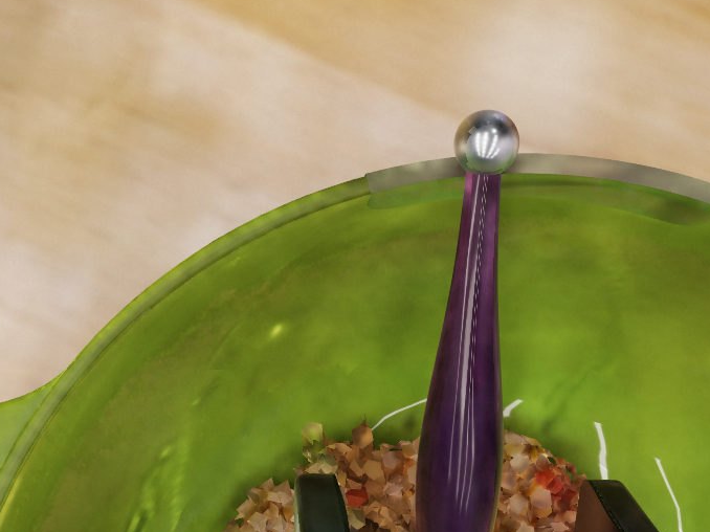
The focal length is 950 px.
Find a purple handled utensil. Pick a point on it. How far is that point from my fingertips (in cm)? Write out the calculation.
Where the fingertips would meet: at (453, 524), depth ≈ 17.1 cm
Purple handled utensil: at (456, 435), depth ≈ 16.7 cm
Ahead = object depth - fingertip depth = 16.7 - 17.1 = -0.4 cm
Right of the fingertips ≈ 0.0 cm
Down from the fingertips ≈ -1.6 cm
Straight-line distance = √(ahead² + right² + down²) = √((-0.4)² + 0.0² + (-1.6)²) = 1.6 cm
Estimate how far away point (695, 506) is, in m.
0.221
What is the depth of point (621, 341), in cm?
20.8
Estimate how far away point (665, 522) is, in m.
0.225
